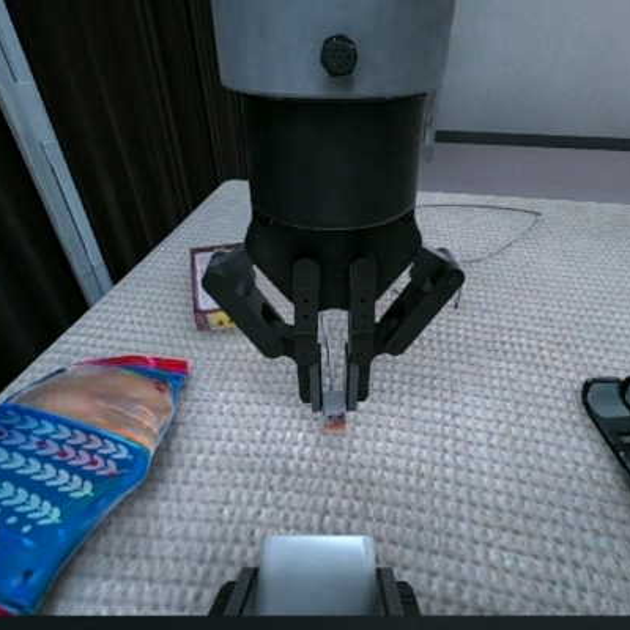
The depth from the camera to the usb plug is 10.4 inches.
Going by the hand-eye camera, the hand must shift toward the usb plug up.
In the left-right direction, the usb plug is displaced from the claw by 0.3 inches to the right.
